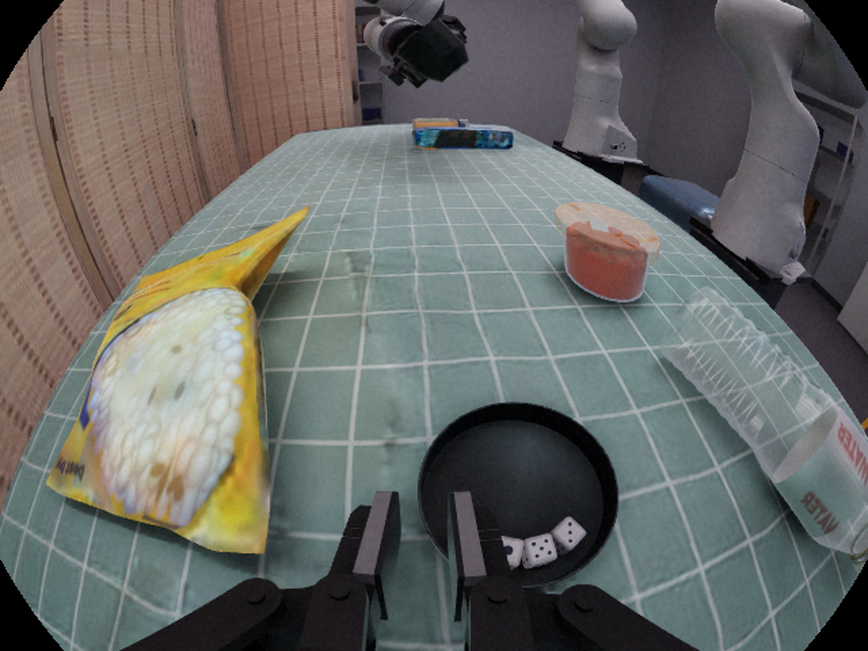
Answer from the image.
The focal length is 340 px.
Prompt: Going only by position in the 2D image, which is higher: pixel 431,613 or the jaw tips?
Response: the jaw tips

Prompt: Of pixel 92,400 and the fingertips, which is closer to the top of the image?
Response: pixel 92,400

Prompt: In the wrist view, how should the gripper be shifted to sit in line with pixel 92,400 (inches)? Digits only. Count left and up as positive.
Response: 7.1, 0.8

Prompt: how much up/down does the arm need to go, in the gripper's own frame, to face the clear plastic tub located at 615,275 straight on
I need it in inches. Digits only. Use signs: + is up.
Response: 3.0

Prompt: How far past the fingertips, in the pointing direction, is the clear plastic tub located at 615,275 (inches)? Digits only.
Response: 5.5

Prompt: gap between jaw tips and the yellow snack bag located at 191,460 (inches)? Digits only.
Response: 3.6

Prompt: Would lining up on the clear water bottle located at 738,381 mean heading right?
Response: yes

